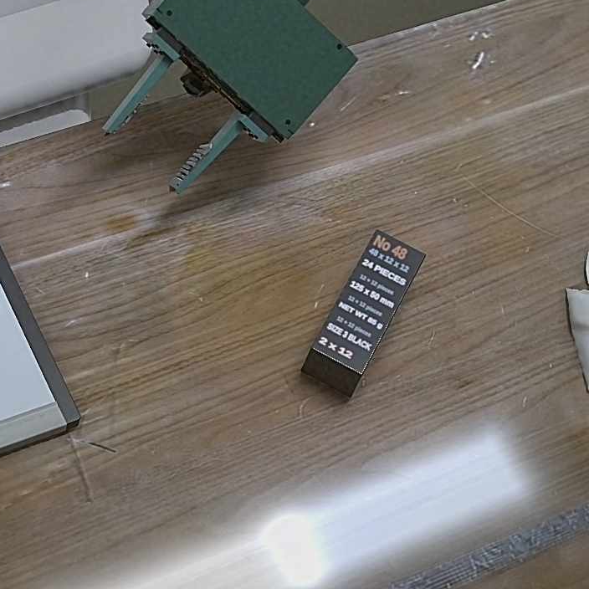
the black box camera depth (metres): 1.6
